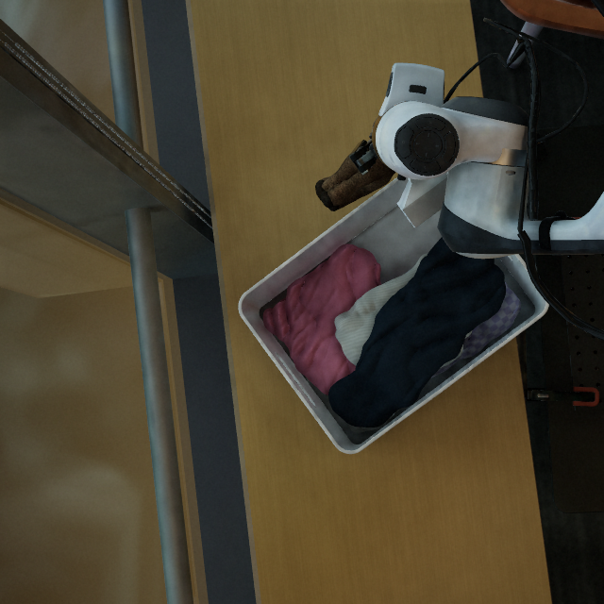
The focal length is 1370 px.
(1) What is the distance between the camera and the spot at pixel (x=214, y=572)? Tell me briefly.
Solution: Looks like 2.89 m.
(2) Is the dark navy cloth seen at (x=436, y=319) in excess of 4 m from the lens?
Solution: No.
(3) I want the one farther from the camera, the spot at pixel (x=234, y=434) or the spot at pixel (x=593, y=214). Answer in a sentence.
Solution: It's the spot at pixel (x=234, y=434).
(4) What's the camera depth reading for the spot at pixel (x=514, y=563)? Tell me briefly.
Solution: Roughly 2.13 m from the viewpoint.
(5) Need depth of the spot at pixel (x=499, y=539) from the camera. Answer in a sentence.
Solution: The camera is 2.13 m from the spot at pixel (x=499, y=539).
